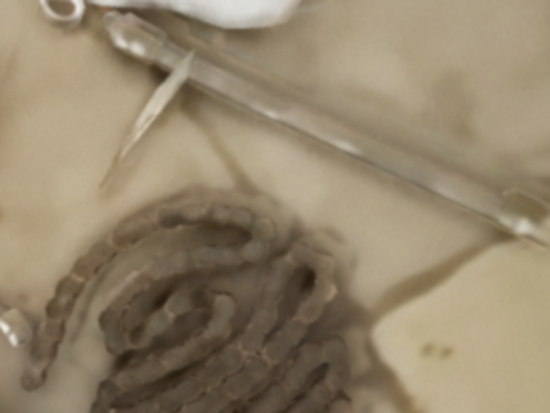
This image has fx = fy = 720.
<question>Is the camera more than 800mm away from the point at (268,120)?
A. Yes B. No</question>
<answer>B.</answer>
<question>Please give distance of the point at (323,292) from the long metal bar @ (281,110).
A. 91mm B. 47mm</question>
<answer>A.</answer>
<question>what depth is the point at (408,175) at
A. 362mm B. 156mm C. 237mm D. 102mm</question>
<answer>A.</answer>
